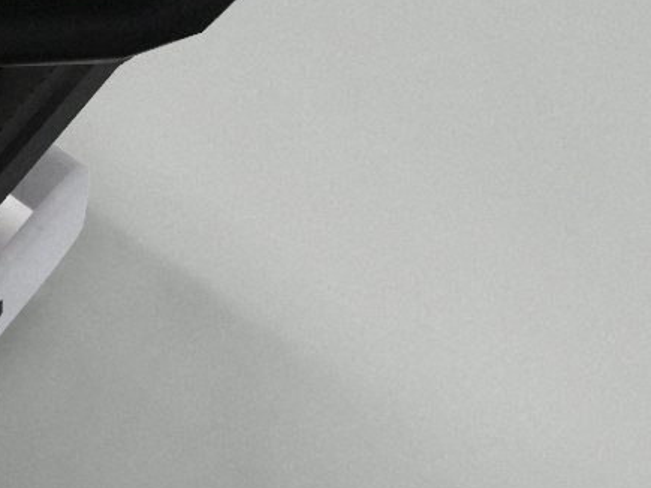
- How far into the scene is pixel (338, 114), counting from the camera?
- I'd say 30.1 centimeters.
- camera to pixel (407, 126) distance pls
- Estimated at 30.3 centimeters.
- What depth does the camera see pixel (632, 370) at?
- Estimated at 29.4 centimeters.
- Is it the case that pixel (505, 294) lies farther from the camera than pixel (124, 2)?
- Yes.
